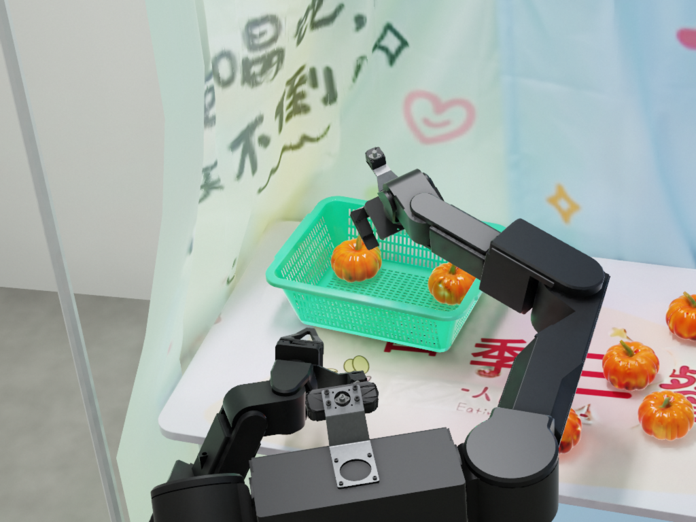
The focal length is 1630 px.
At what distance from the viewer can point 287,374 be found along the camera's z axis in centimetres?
233.7

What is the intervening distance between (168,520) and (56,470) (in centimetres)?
160.7

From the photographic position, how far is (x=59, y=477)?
3545 millimetres

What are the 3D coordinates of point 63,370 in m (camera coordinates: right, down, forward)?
(-0.671, 0.259, 3.843)

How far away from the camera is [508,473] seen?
6.621 feet

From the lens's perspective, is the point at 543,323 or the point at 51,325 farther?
the point at 51,325

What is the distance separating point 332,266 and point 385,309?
24.5 centimetres

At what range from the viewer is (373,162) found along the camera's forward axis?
257.2cm

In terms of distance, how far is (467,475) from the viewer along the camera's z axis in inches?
80.42

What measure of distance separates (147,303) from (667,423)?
1901mm

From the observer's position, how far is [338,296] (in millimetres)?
2607

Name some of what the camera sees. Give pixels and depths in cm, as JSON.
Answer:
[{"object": "green plastic basket", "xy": [336, 223], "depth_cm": 284.2}, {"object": "orange pumpkin", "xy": [658, 412], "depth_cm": 240.6}]

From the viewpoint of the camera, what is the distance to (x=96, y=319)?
399.3cm

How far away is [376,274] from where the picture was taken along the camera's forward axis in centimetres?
281.5

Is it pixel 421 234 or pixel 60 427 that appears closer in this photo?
pixel 421 234

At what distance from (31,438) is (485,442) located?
183.0 centimetres

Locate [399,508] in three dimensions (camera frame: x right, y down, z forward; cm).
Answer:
(6.4, 30.5, 201.0)

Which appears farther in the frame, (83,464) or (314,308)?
(83,464)
